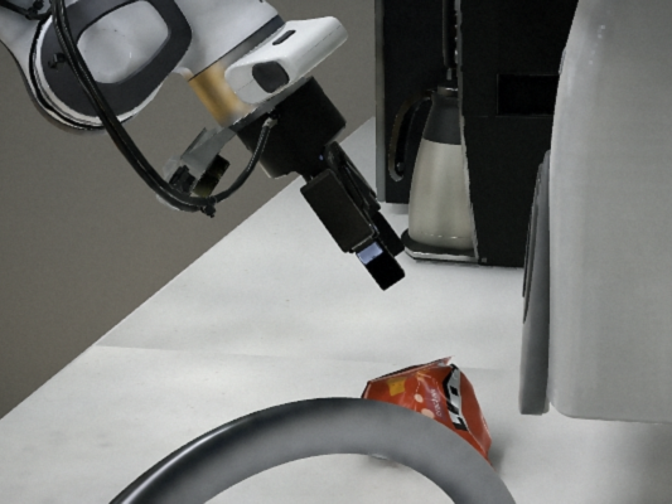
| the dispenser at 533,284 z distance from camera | 33.2 in |
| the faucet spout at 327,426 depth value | 19.0 in |
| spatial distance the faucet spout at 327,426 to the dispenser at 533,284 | 14.9 in |
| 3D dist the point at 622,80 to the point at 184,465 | 15.7 in |
